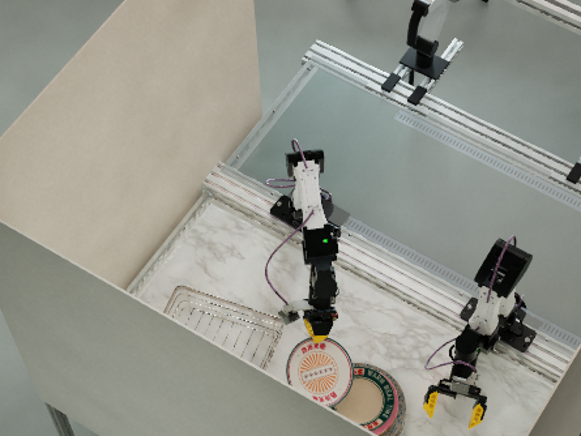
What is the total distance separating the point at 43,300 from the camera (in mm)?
3108

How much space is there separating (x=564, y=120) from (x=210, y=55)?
5.862 feet

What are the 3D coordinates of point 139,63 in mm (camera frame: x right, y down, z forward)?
(-357, -364, 3364)

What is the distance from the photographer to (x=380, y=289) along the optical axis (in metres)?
3.851

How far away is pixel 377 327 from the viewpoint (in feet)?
12.391

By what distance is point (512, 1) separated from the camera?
3.103 metres

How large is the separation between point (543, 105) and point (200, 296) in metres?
1.791

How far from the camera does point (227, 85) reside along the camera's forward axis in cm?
388.0

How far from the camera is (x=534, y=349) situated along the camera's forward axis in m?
3.730

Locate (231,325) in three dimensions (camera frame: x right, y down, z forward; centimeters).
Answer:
(-15.6, 28.6, 379.4)

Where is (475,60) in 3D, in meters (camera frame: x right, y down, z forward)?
(0.676, -0.573, 5.190)

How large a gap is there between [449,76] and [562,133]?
0.461m

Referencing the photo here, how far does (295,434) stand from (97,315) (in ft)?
1.612

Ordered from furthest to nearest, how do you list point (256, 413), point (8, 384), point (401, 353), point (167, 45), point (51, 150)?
point (8, 384), point (401, 353), point (167, 45), point (51, 150), point (256, 413)

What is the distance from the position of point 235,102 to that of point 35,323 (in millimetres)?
1005

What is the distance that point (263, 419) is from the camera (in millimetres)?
2881

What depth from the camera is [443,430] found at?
3.616 metres

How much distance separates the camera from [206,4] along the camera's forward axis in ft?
11.591

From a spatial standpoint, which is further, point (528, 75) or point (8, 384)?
point (528, 75)

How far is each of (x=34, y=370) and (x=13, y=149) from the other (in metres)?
0.758

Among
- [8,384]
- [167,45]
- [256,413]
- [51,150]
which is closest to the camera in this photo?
[256,413]

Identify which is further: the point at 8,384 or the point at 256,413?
the point at 8,384

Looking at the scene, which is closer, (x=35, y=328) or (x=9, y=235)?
(x=9, y=235)
